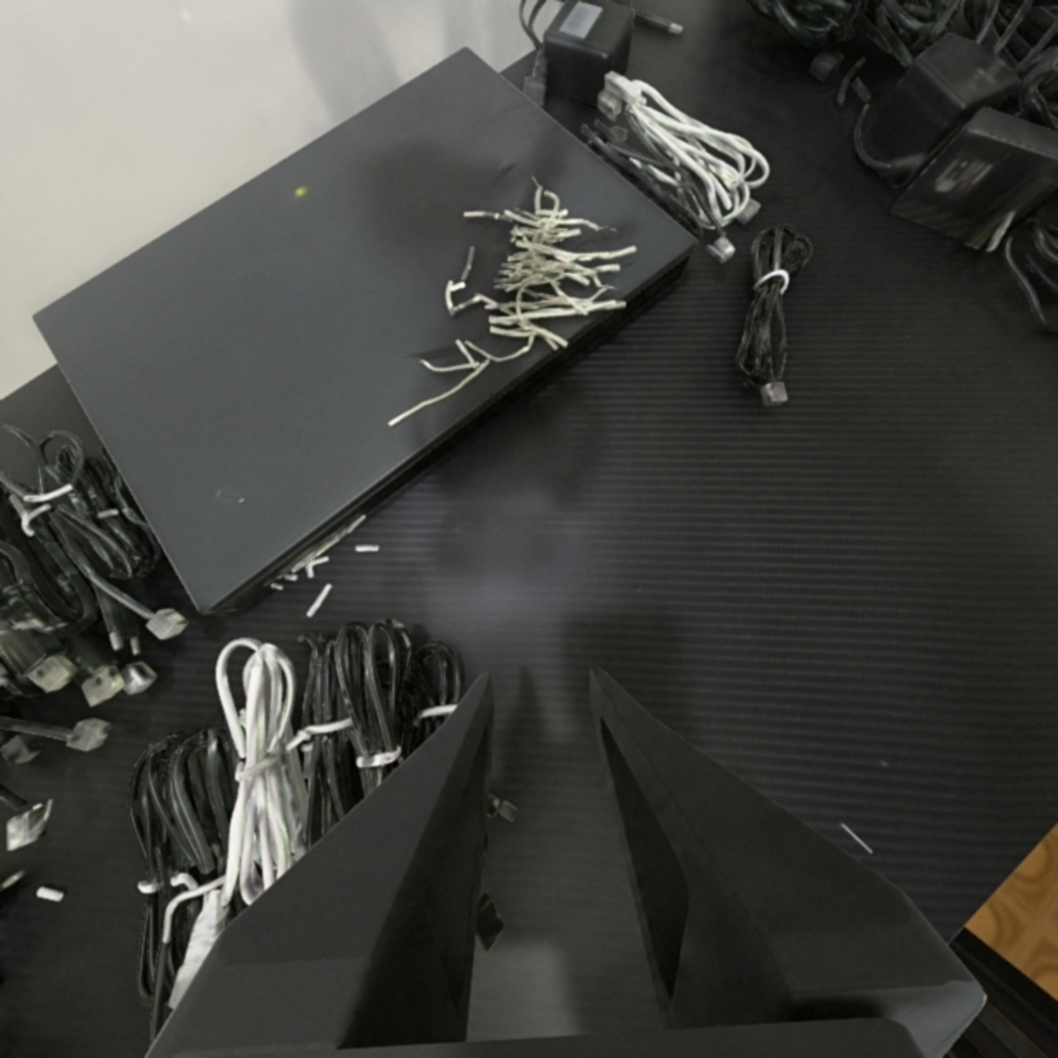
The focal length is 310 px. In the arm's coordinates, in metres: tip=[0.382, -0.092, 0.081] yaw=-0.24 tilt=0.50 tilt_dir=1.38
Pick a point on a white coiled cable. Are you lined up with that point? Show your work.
White coiled cable: at (623, 87)
Going straight down, the gripper lands at: (540, 647)
Offset right in the picture ~ 0.075 m
Offset up in the picture ~ 0.349 m
Picture right, in the arm's axes = (cos(yaw), sin(yaw)) = (cos(-0.24), sin(-0.24)) = (0.971, -0.238)
Picture up, in the arm's axes = (-sin(yaw), cos(yaw)) = (0.238, 0.971)
Move = offset right * picture right + offset up * picture up = 0.075 * (0.971, -0.238) + 0.349 * (0.238, 0.971) = (0.156, 0.321) m
Goal = tip + move = (0.382, -0.092) + (0.156, 0.321) = (0.538, 0.229) m
Length of the move = sqrt(0.156**2 + 0.321**2) = 0.357 m
Lined up (within 0.02 m)? 0.357 >= 0.02, so no
